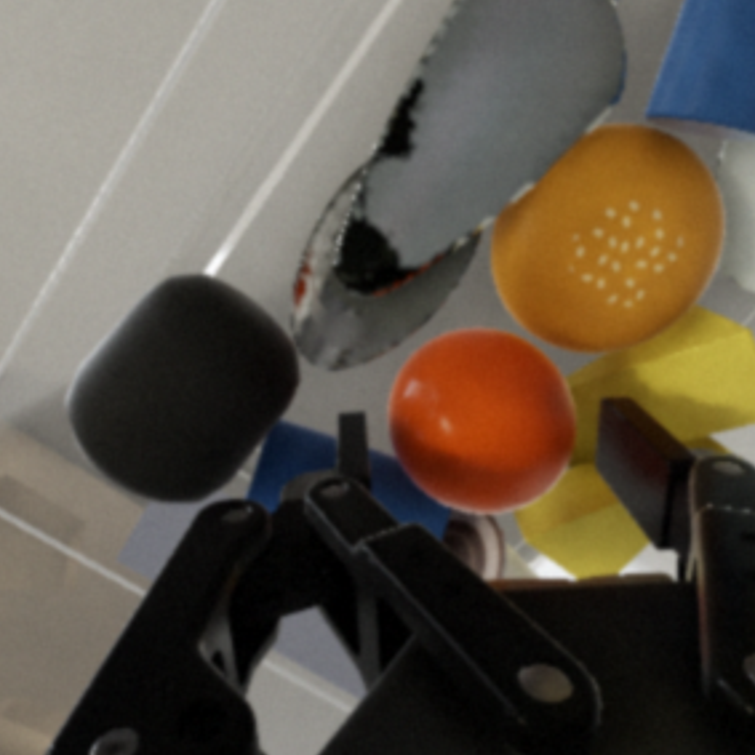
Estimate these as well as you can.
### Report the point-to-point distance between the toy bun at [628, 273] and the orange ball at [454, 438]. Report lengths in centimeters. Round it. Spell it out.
Six centimetres

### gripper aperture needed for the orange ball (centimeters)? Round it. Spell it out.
Five centimetres

